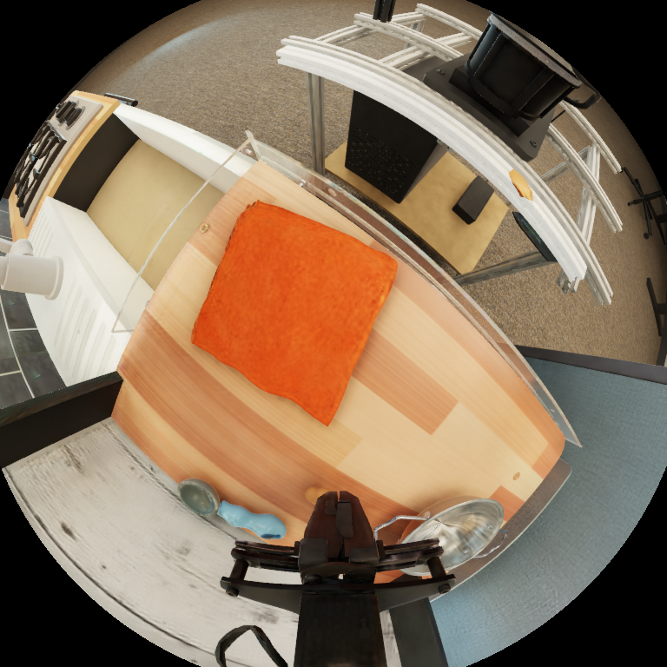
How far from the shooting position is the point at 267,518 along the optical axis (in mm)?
147

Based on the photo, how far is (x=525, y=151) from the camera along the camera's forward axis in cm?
13.5

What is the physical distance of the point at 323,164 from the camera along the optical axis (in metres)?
0.467

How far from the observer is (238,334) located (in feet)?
0.466

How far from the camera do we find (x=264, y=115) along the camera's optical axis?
639 millimetres

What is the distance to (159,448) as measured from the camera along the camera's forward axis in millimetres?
151

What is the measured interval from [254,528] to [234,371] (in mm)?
123

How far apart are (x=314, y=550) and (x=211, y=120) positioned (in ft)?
3.892

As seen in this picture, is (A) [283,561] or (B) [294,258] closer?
(A) [283,561]

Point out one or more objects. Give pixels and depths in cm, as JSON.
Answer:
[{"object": "scoop", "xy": [206, 499], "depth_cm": 14.8}, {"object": "silver metal bowl", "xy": [462, 515], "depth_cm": 16.0}, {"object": "orange cloth", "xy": [290, 298], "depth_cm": 14.1}]

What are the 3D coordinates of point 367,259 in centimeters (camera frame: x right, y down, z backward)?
(2.0, -4.4, -14.2)

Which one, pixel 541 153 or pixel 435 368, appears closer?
pixel 435 368

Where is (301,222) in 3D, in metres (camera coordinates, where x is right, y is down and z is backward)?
(-0.019, -0.068, -0.141)

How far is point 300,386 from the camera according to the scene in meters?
0.144

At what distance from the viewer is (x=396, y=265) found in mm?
144

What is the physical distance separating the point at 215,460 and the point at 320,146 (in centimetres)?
54.0

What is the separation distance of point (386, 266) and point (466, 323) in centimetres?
6.9
